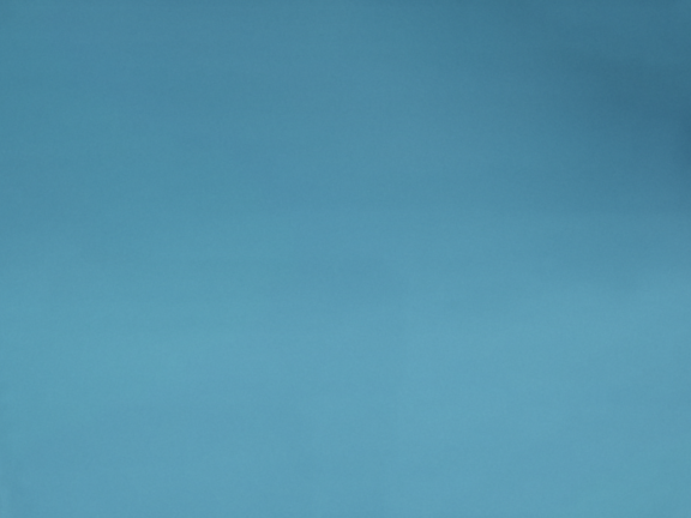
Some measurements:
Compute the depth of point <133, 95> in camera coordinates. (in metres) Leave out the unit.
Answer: 0.059
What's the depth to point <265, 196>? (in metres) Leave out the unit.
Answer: 0.062
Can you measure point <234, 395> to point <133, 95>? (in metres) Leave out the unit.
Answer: 0.023
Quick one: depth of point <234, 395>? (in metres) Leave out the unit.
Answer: 0.071
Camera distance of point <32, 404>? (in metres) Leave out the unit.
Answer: 0.072
